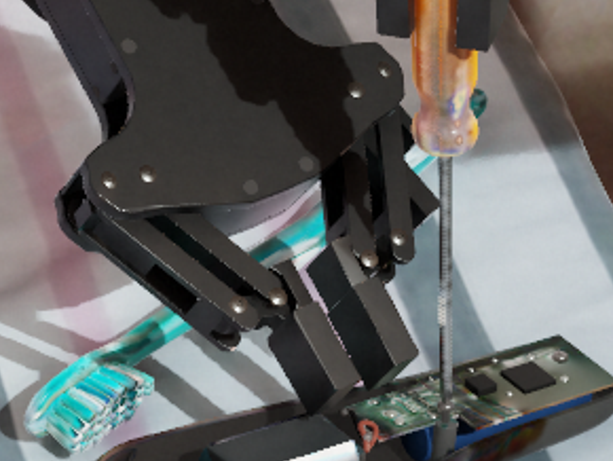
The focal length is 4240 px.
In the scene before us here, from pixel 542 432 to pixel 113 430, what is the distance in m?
0.105

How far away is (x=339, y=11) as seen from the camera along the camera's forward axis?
3.914 feet

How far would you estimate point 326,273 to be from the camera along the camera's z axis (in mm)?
997

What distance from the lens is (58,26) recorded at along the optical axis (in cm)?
100.6

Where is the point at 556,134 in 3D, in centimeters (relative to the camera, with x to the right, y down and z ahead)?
(6.7, -2.6, 113.9)

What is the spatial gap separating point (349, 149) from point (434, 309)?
0.082 metres

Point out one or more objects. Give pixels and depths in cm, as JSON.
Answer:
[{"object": "orange screwdriver", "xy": [440, 96], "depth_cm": 94.2}, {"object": "teal toothbrush", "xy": [83, 404], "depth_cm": 102.0}]

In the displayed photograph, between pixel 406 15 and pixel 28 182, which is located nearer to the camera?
pixel 406 15

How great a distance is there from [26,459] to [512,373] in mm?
119

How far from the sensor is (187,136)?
983mm

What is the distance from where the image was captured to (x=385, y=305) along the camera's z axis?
98.9 cm

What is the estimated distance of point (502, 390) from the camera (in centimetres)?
101.7

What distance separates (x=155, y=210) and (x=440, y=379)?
0.080 meters

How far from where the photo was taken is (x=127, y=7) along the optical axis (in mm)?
991

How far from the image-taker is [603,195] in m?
1.115

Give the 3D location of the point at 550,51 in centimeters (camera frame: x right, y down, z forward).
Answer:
(12.6, -9.2, 218.7)
